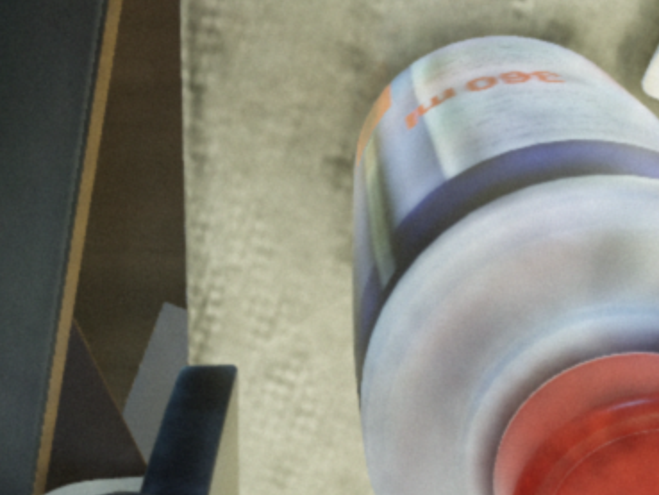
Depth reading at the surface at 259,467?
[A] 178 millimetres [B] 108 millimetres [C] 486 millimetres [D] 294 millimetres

[D]

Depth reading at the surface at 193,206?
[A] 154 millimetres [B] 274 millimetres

[B]

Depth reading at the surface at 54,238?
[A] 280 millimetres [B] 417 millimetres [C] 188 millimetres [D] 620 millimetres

[A]

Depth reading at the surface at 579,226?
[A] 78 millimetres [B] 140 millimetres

[B]

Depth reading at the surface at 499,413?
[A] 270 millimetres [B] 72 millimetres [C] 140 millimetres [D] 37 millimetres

[C]

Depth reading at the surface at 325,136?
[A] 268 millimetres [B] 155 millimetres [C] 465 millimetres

[A]

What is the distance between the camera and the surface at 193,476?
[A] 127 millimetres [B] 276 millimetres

[A]

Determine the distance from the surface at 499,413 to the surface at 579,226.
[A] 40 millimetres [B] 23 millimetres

[B]

